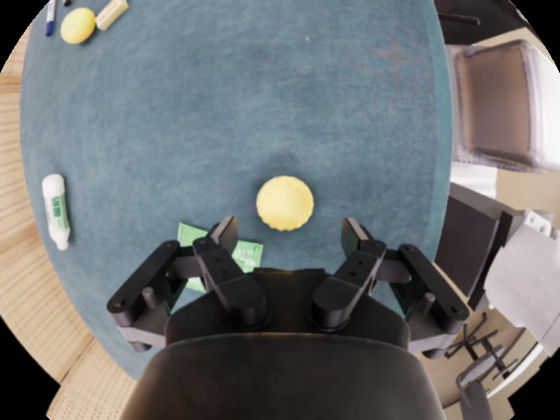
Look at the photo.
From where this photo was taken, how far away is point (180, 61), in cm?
~15.6cm
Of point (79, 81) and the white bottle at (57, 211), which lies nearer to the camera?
Point (79, 81)
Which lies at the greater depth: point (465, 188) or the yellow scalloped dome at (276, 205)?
Point (465, 188)
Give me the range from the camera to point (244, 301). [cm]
~5.9cm
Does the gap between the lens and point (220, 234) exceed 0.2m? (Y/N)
N
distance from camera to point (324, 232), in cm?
~20.7cm
